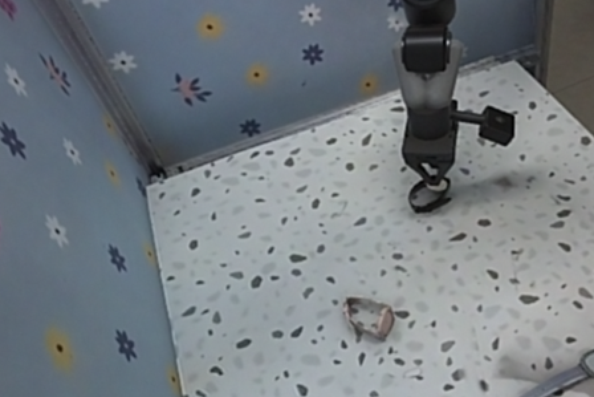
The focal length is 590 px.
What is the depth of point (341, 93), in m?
1.10
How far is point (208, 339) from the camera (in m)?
0.77
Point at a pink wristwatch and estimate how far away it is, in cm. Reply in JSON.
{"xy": [382, 324], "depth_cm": 71.7}
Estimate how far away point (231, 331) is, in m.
0.77
